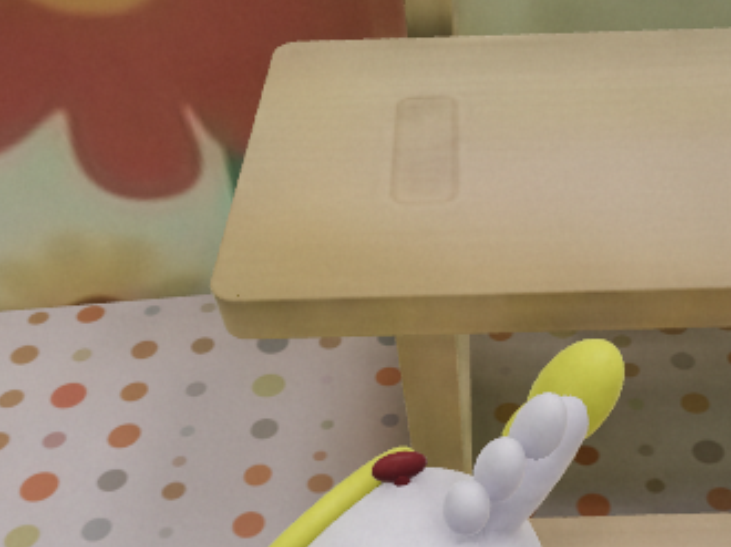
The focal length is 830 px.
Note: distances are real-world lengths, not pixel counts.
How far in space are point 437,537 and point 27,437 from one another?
0.611 ft

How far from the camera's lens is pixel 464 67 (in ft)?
0.490

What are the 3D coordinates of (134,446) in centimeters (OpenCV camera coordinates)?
(-6.3, 4.8, 23.6)

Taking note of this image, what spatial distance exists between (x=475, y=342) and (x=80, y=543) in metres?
0.120

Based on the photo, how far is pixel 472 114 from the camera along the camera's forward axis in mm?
139

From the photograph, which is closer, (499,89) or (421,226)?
(421,226)

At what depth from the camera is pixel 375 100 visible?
145mm

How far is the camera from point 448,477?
3.88 inches

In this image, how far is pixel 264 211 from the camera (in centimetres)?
12.7

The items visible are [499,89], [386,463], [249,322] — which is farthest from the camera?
[499,89]

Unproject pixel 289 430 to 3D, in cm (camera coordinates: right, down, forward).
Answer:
(-2.1, 4.4, 23.3)

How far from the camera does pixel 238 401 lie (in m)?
0.243

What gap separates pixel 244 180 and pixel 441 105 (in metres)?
0.035

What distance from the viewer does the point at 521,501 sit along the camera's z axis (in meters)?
0.086

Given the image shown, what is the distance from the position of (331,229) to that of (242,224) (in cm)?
1.3

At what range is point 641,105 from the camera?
0.136 metres

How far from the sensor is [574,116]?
0.444ft

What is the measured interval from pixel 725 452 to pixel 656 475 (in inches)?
0.80

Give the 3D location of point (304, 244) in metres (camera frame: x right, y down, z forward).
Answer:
(-0.008, -0.004, 0.120)

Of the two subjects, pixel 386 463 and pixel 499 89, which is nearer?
pixel 386 463

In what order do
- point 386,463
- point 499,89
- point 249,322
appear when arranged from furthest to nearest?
1. point 499,89
2. point 249,322
3. point 386,463

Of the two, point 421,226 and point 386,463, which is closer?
point 386,463
